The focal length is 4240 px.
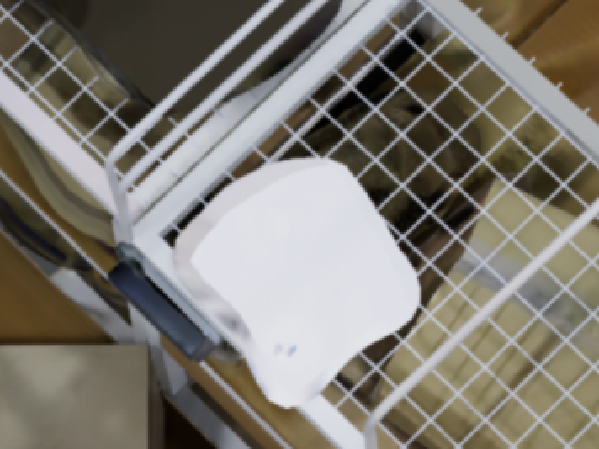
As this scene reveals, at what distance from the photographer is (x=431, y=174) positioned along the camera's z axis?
4606 mm

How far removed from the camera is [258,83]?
14.466 ft

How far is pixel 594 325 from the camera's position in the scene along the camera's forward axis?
14.358ft

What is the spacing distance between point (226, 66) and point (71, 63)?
0.957 ft

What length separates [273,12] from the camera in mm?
4428

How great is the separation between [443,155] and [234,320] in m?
0.376

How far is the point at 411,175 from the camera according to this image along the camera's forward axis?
14.482 feet

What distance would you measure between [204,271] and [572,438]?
41.9 cm

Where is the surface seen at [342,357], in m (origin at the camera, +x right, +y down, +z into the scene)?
(0.044, 0.137, 4.354)

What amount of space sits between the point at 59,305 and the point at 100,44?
0.696 meters

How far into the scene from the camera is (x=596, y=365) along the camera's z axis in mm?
4351

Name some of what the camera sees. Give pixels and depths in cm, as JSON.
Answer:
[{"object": "white slab", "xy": [300, 271], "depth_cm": 437.8}]

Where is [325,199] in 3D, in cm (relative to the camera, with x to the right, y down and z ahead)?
(2.7, -2.6, 439.7)

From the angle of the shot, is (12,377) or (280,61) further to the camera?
(12,377)

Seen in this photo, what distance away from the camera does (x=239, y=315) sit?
4.369m

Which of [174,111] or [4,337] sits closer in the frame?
[174,111]

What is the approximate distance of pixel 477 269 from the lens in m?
4.383
